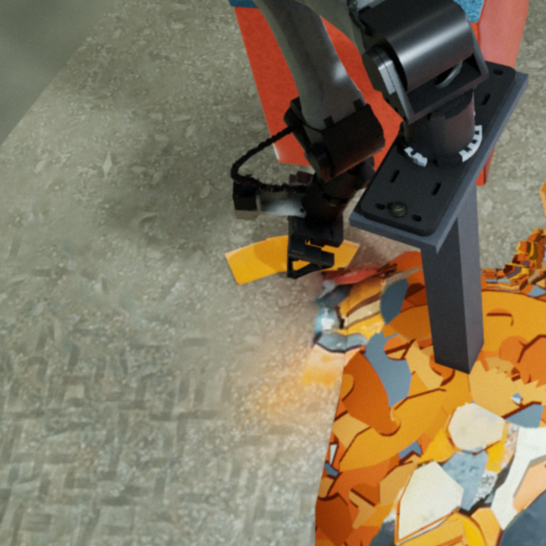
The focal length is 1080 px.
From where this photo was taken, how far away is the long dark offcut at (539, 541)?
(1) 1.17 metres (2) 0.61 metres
1
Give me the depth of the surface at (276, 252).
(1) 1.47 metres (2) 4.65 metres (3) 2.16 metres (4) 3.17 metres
1
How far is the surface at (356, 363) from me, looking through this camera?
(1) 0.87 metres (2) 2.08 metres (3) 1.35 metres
3
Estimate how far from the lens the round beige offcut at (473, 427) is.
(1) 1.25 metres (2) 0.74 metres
1
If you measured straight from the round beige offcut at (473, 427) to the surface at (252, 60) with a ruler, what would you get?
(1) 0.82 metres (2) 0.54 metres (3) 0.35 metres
2
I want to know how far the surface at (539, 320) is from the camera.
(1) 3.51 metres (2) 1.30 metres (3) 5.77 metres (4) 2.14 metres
2
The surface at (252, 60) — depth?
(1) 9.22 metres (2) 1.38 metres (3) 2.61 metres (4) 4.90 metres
2
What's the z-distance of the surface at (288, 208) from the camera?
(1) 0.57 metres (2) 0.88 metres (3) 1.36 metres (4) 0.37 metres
3
